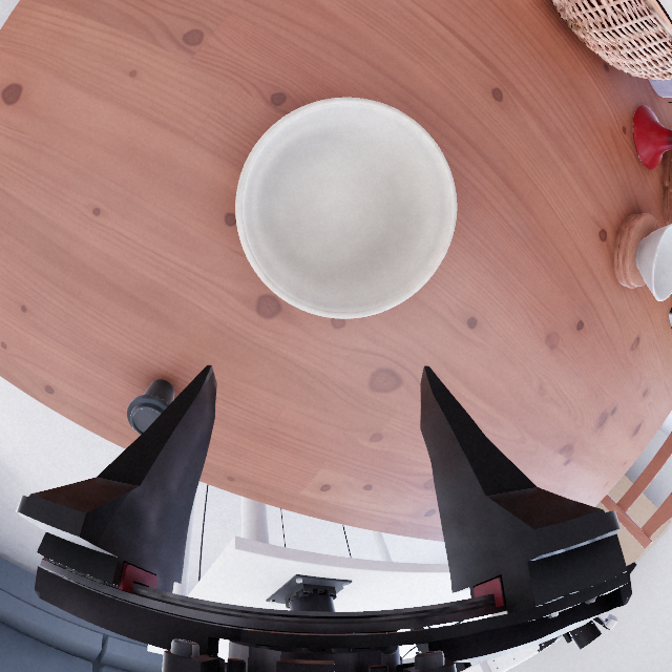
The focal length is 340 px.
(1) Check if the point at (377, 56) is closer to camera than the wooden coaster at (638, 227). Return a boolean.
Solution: true
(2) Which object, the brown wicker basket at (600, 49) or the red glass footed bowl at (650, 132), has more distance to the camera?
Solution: My answer is the red glass footed bowl.
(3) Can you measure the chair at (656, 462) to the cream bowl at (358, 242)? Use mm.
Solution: The distance is about 981 mm.
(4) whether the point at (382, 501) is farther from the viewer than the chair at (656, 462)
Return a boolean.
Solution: false
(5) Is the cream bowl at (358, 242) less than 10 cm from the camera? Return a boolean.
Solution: false
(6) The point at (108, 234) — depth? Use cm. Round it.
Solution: Close to 19 cm.
